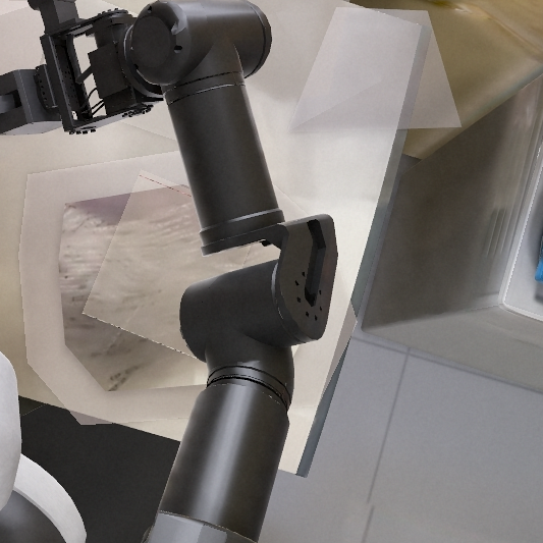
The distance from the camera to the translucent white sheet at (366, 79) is 5 ft.
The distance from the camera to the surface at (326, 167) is 5 ft.
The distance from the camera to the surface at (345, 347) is 5 ft.
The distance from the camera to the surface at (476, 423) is 7 ft.
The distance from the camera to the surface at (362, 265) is 5 ft.
